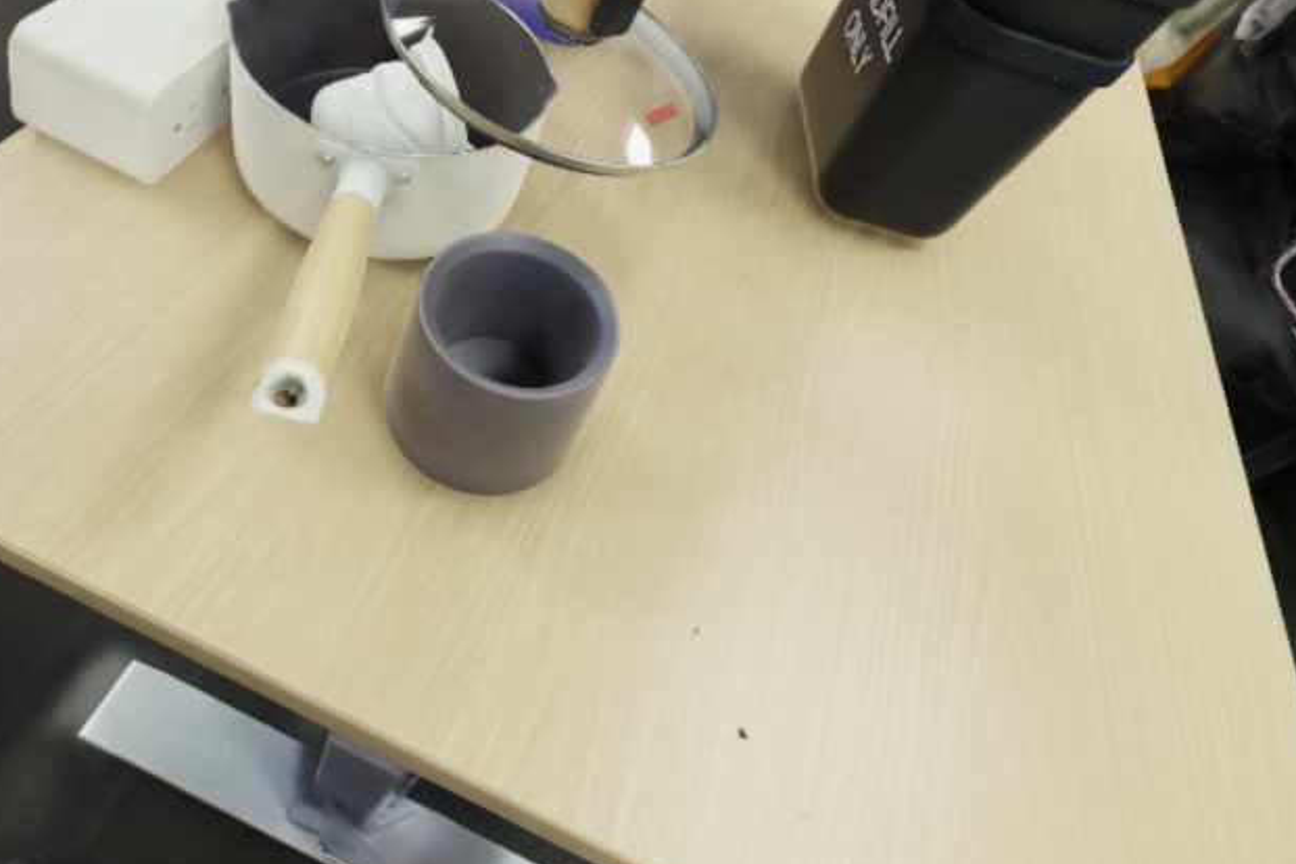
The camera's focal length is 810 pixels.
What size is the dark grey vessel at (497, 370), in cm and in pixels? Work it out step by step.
Physical span: about 11.8 cm
Opposite edges: (453, 490), (547, 240)
Apparent span = sqrt((547 - 453)^2 + (490 - 240)^2) = 267 px
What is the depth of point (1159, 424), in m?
0.53
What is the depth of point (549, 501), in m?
0.37
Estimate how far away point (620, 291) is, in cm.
46.7
